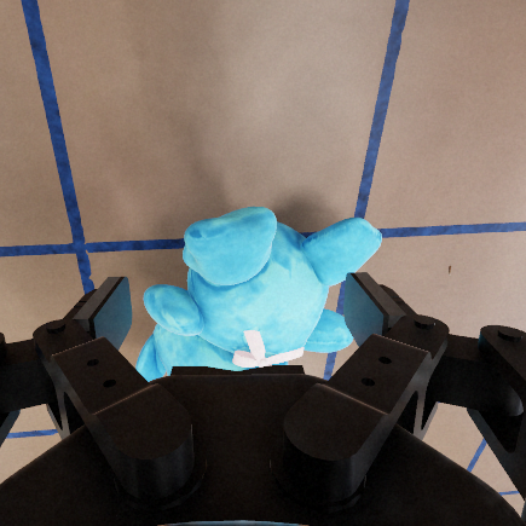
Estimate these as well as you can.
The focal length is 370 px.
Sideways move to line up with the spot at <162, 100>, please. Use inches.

2.1 in to the left

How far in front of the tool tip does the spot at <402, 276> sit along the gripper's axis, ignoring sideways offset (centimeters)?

~19.8 cm

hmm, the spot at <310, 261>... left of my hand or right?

right

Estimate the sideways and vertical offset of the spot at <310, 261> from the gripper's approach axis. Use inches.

2.1 in to the right, then 1.0 in down

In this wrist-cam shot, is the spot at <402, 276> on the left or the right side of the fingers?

right

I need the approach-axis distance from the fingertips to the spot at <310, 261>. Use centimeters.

~10.8 cm

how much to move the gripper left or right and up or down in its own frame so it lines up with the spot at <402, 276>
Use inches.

6.4 in to the right, then 2.9 in down

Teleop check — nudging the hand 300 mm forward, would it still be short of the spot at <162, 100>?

no

